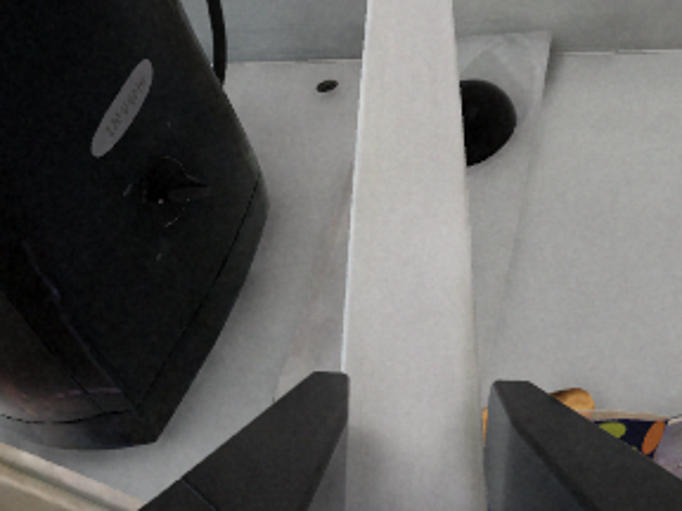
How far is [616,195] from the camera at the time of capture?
41.1 centimetres

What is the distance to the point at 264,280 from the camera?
0.436m

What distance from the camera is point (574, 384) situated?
0.361m

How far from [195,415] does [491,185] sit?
0.157 m

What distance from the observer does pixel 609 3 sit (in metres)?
0.446

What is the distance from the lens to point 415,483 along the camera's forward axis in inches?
4.42

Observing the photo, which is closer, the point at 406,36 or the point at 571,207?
the point at 406,36

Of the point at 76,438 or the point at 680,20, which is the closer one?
the point at 76,438

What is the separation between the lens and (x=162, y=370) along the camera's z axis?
0.386 meters

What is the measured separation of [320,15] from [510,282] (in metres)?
0.185

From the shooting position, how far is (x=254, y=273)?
1.444 ft

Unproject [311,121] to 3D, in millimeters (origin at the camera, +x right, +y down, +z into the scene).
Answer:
(-15, -67, 496)

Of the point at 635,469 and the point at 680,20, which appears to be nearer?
the point at 635,469

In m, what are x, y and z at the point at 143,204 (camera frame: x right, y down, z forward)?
(-0.072, -0.019, 0.359)

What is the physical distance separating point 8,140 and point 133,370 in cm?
11.1

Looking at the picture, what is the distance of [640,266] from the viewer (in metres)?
0.385

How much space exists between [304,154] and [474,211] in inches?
3.88
